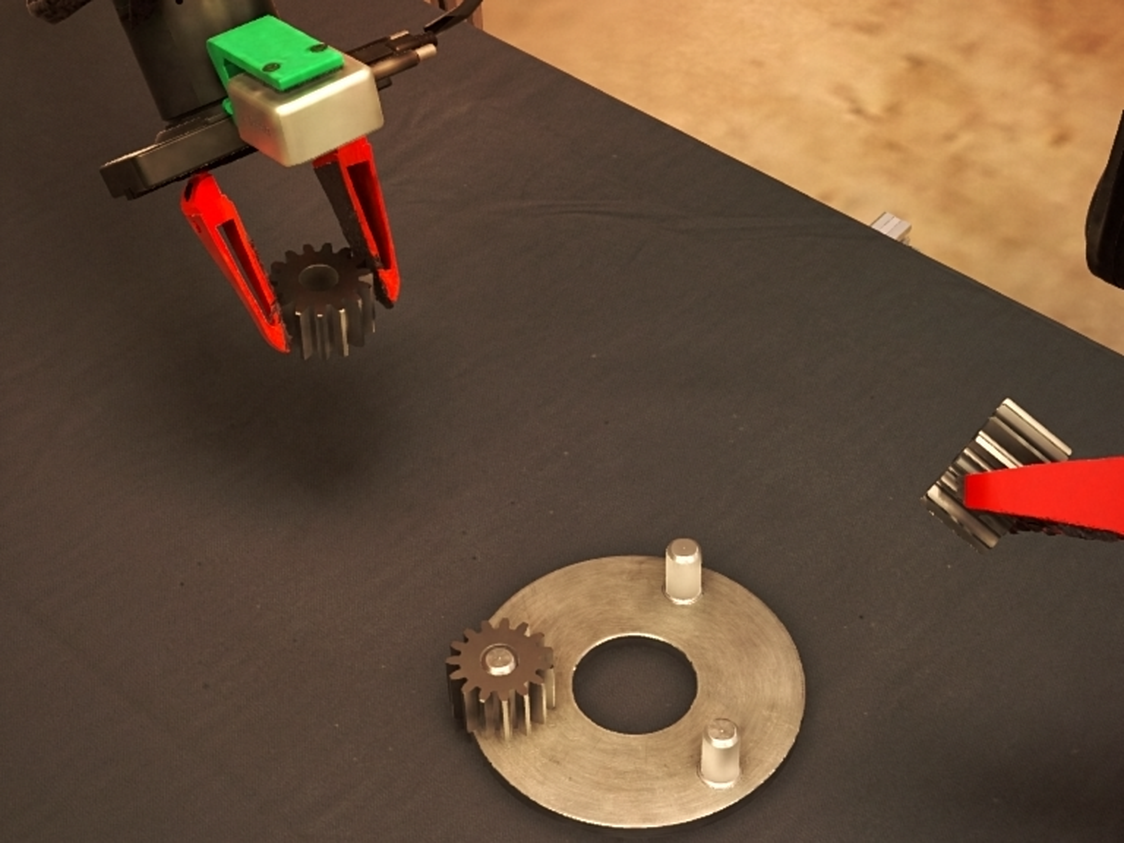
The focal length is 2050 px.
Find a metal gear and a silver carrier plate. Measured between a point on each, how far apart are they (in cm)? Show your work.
Metal gear: at (330, 289), depth ~ 80.1 cm
Silver carrier plate: at (654, 770), depth ~ 79.5 cm
Difference in the image plane ~ 22.6 cm
Depth difference = 80.1 - 79.5 = 0.6 cm
Straight-line distance = sqrt(difference in the image plane**2 + depth difference**2) = sqrt(22.6**2 + 0.6**2) = 22.6 cm
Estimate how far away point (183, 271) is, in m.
1.027
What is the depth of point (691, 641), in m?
0.840
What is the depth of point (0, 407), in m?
0.961
